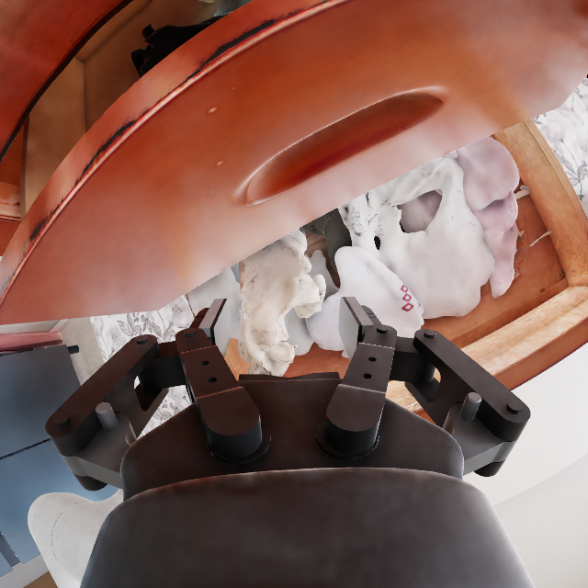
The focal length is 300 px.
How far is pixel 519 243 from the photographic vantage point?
0.779 ft

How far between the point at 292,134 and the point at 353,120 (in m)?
0.039

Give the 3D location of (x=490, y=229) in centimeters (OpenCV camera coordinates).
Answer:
(18.0, -6.0, 23.0)

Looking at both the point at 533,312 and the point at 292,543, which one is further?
the point at 533,312

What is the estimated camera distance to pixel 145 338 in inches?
4.03

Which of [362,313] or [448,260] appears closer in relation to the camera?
[362,313]

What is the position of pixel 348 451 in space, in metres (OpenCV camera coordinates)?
(0.012, 0.034, 0.058)

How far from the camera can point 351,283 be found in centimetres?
24.8

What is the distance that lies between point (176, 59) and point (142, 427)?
0.116m

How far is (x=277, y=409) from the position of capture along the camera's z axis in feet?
0.243

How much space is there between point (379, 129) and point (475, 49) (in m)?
0.059

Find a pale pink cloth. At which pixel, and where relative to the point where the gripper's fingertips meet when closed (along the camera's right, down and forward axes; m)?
[488,172], offset (0.182, -0.123, 0.062)

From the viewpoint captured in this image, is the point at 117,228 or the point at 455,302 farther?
the point at 455,302

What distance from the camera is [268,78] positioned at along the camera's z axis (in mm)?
65

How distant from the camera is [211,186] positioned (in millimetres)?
106

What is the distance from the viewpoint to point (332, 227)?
10.45 inches

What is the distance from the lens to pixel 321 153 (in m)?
0.126

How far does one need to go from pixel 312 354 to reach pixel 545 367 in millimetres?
217
